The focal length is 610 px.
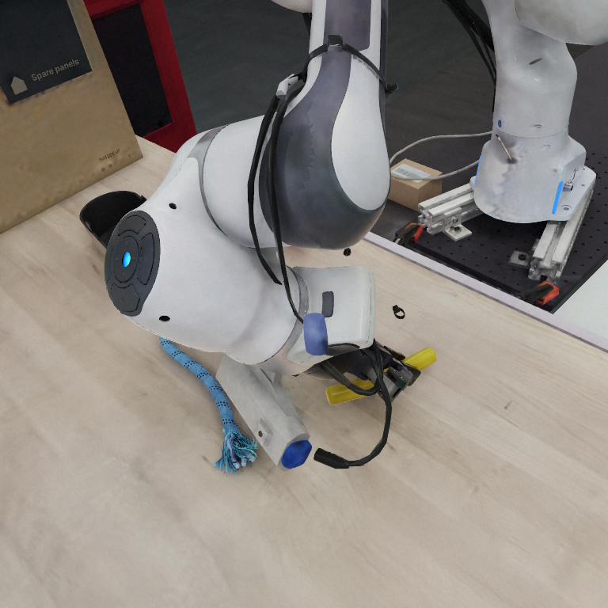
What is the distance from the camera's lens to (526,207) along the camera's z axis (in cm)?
96.5

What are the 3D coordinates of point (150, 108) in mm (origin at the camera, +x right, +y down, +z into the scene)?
(-462, -591, 1829)

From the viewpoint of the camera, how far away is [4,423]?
0.709 m

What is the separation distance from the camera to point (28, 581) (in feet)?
1.852

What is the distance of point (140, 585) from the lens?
1.802 ft

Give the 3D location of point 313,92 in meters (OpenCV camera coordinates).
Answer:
(0.006, -0.137, 0.392)

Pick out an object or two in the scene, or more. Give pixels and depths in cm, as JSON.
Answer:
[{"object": "blue rope", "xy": [207, 378], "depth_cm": 70.6}]

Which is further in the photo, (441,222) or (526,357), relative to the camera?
(441,222)

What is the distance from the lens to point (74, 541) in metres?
0.588

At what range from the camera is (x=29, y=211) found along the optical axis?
1035mm

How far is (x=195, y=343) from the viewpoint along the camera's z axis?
1.440 feet

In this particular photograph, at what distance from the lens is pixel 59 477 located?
64.5 cm

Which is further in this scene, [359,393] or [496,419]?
[496,419]

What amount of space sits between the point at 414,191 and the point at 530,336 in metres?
0.486

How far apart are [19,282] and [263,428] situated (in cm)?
57.5

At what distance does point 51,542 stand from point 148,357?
24.3 cm

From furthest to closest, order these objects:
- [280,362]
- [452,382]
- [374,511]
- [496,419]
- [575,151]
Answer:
[575,151]
[452,382]
[496,419]
[374,511]
[280,362]

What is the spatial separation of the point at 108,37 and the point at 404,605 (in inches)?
63.84
